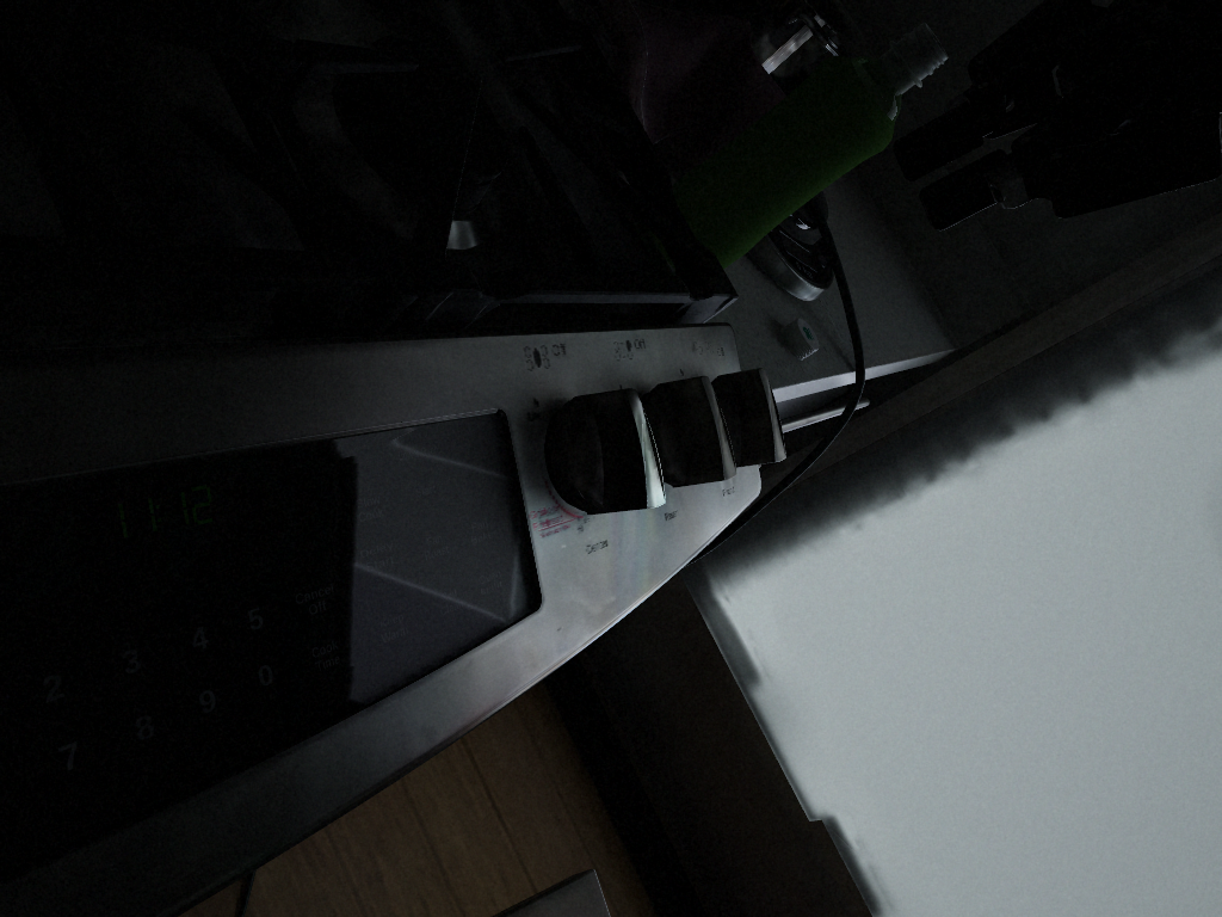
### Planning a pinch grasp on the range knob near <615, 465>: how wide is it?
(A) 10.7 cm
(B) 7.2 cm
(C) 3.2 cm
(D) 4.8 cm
D

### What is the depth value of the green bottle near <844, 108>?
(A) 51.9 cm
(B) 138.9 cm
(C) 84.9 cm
A

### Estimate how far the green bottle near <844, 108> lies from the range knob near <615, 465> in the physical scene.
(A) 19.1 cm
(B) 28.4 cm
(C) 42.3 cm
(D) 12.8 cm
B

